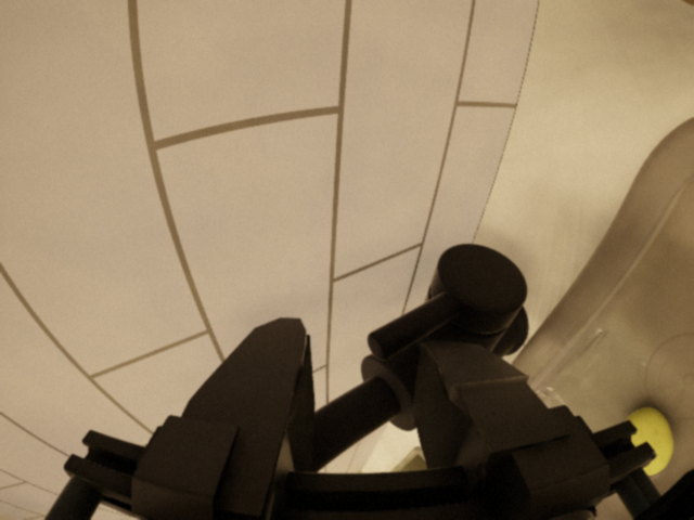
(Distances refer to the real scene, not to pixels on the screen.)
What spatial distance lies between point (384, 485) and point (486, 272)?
0.223 feet

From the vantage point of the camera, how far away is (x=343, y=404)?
3.73 inches

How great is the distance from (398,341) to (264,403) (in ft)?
0.12

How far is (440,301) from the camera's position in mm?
80

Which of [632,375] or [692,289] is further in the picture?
[632,375]

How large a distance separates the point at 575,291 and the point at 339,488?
0.328 ft

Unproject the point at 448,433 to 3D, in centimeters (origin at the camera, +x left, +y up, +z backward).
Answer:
(-1.6, -2.8, -4.4)

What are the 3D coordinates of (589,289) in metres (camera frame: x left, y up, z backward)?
(-0.082, -0.010, -0.086)

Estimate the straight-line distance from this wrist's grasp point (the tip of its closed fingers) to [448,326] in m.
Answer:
0.03

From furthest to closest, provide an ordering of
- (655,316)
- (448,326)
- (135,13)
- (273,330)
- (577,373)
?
(577,373)
(655,316)
(448,326)
(273,330)
(135,13)

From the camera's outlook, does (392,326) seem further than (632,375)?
No

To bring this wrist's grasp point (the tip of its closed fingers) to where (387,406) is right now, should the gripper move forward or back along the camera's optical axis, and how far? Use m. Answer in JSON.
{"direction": "forward", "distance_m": 0.020}

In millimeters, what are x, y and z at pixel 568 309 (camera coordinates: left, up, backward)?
(-80, -18, -95)

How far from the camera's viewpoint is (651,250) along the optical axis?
100 mm

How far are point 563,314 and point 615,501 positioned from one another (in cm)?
19.6

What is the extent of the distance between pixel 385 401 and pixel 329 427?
2.1cm

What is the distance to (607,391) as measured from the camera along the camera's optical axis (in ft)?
0.47

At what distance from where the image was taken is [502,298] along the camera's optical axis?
0.08 metres

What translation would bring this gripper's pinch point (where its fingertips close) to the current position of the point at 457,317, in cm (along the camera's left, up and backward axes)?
(-2.6, 0.7, -0.7)

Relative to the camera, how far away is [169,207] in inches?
2.04

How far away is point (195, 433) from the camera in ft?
0.12

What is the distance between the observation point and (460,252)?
0.09 metres

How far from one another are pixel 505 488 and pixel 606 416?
20.3 centimetres

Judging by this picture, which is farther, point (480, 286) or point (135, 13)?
point (480, 286)

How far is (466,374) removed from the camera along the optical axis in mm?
51

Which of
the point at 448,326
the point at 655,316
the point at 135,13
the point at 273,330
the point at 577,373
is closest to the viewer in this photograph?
the point at 135,13

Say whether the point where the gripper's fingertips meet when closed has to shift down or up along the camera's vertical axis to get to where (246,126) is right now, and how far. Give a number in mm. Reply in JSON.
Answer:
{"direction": "up", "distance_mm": 47}
